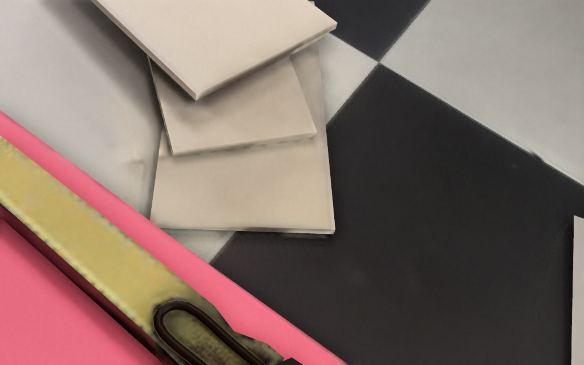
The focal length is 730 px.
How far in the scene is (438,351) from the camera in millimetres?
234

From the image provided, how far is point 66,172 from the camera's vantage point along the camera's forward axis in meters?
0.233

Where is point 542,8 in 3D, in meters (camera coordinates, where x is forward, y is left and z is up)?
(0.343, -0.118, 0.082)

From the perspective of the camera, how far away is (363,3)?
0.320 m

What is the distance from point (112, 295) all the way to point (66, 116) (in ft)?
0.276

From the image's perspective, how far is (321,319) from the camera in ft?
0.761

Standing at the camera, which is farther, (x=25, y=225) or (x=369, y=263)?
(x=369, y=263)

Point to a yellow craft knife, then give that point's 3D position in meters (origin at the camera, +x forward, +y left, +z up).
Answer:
(72, 239), at (0.208, 0.063, -0.016)

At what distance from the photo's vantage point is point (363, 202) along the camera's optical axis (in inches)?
10.26

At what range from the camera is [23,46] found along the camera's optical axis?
0.270 m

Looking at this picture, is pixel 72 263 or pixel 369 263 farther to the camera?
pixel 369 263

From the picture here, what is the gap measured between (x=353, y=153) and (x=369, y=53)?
54 millimetres

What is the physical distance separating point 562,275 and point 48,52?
20.5 centimetres

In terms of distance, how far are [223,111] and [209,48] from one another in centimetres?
2.3

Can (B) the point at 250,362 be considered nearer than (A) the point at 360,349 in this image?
Yes

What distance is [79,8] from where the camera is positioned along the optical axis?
0.287 metres

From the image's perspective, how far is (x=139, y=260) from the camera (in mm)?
208

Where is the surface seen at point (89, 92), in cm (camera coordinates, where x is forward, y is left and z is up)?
(26.5, 7.4, 3.3)
